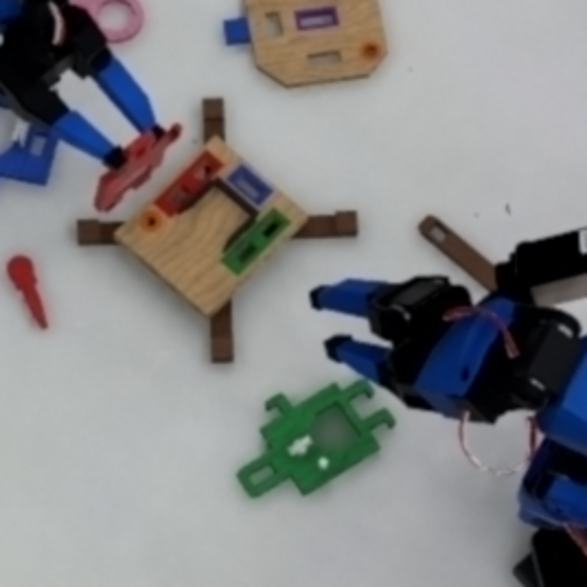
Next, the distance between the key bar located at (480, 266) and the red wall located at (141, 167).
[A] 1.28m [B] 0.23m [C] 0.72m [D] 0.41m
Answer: [B] 0.23m
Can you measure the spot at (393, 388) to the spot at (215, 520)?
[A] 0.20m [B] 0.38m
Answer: [A] 0.20m
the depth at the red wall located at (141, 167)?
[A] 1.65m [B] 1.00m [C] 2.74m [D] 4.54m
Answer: [A] 1.65m
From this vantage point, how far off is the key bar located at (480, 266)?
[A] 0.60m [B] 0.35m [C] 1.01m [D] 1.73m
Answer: [D] 1.73m
